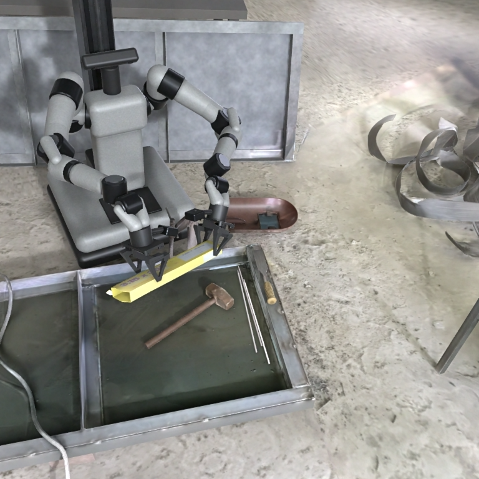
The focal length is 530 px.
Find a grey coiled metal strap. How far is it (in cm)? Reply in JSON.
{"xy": [460, 211], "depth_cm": 233.7}
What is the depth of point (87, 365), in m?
1.64
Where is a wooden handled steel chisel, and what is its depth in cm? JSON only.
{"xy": [261, 267], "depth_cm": 186.0}
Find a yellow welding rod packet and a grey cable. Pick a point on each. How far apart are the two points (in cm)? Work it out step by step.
Yellow welding rod packet: pixel (173, 268), depth: about 143.3 cm
Grey cable: pixel (42, 433), depth: about 142.4 cm
Offset across the image: about 56.3 cm
Depth offset = 143.3 - 142.4 = 0.9 cm
Total distance = sqrt(offset across the image^2 + depth offset^2) = sqrt(56.3^2 + 0.9^2) = 56.3 cm
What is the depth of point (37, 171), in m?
2.43
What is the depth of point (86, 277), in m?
1.88
